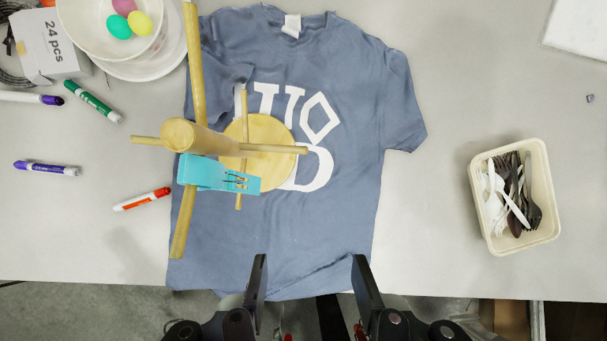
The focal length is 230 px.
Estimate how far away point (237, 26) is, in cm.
46.0
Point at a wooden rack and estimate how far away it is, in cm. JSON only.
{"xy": [245, 141], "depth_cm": 36.4}
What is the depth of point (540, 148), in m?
0.466
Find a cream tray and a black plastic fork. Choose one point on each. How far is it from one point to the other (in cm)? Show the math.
Cream tray: pixel (545, 188), depth ≈ 47.8 cm
Black plastic fork: pixel (534, 214), depth ≈ 49.0 cm
Offset in the image plane ≈ 5.5 cm
Depth offset = 49.0 - 47.8 = 1.2 cm
Total distance = sqrt(offset in the image plane^2 + depth offset^2) = sqrt(5.5^2 + 1.2^2) = 5.6 cm
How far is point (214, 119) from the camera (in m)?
0.459
